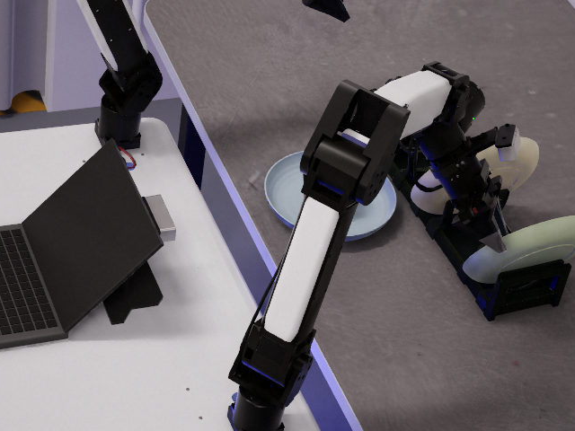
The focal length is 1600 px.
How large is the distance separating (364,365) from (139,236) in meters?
0.343

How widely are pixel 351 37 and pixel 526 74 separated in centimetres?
29.9

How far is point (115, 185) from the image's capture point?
6.968 feet

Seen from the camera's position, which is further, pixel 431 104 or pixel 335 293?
pixel 335 293

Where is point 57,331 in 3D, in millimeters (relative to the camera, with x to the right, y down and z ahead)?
(-295, 150, 2064)

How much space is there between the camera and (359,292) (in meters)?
2.224

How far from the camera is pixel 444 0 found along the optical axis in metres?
2.831

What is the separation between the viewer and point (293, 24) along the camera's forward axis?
2711 mm

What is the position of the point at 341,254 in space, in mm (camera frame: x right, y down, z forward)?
(77, 56, 2279)

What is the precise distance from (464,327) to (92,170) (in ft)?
1.801

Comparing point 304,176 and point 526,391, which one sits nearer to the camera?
point 304,176

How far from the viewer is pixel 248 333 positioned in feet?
6.351

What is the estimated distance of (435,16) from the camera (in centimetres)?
278.7

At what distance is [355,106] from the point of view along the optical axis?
1827 mm

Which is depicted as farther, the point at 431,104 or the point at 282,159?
the point at 282,159

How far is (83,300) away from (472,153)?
0.534m

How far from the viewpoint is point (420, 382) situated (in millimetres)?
2107
